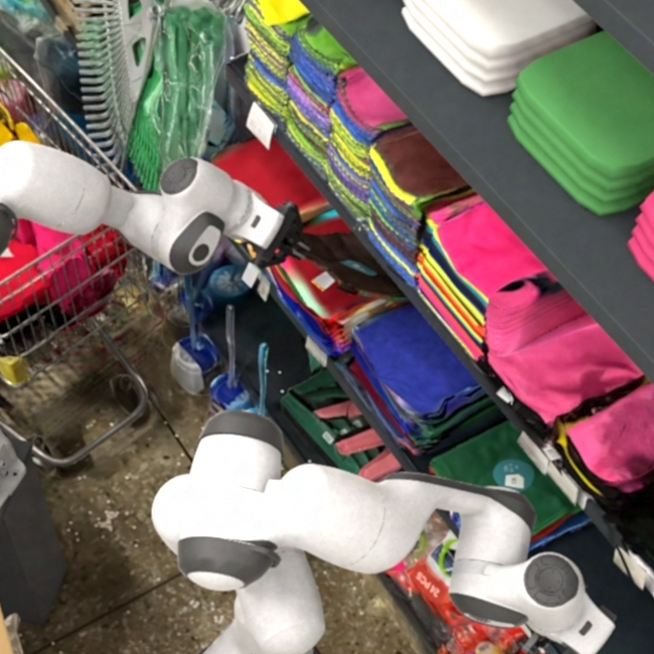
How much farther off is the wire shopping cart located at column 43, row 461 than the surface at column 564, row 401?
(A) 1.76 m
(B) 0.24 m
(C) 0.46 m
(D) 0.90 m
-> (D) 0.90 m
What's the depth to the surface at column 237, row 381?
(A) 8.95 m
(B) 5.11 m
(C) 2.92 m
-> (C) 2.92 m
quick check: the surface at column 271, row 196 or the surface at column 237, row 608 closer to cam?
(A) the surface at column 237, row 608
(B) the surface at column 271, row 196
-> (A) the surface at column 237, row 608
